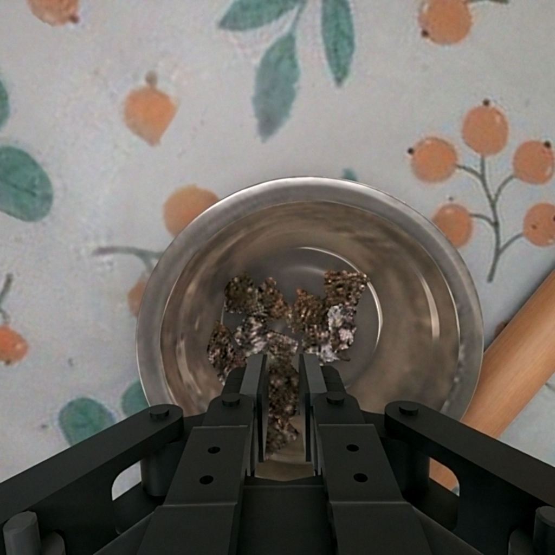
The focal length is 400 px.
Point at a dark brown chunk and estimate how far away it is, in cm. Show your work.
Location: (238, 301)
Edge pixels: (243, 271), (244, 312)
Size in pixels = √((244 - 243)² + (312 - 271)²) = 41 px
True size ≈ 1.9 cm
Depth = focal length × true size / size in pixels = 400 × 1.9 / 41 = 18.5 cm
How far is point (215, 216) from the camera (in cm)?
14.7
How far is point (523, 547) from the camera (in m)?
0.070
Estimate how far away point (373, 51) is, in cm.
17.8
